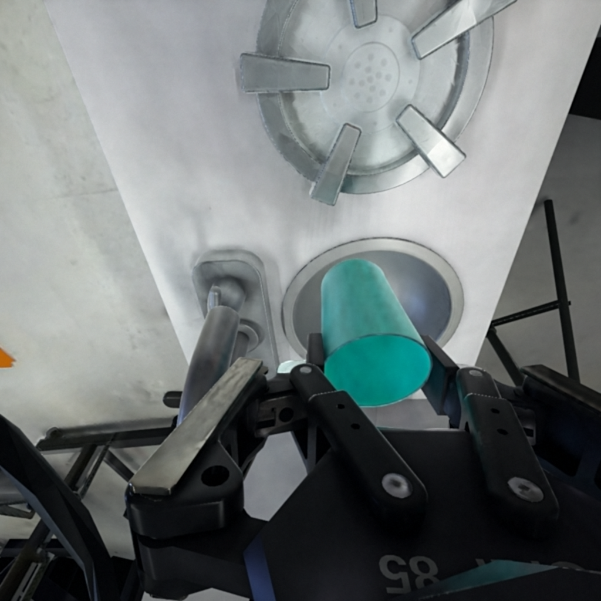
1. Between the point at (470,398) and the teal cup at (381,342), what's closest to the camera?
Pretty sure it's the point at (470,398).
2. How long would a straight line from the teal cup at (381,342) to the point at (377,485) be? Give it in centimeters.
I'd say 11.9 cm.
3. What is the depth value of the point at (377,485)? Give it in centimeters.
The point at (377,485) sits about 6.5 cm away.
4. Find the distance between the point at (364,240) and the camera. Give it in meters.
Depth: 0.253 m.
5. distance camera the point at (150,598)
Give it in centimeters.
Somewhere near 24.8 cm.
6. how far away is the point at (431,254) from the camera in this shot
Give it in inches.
I'd say 10.1 in.
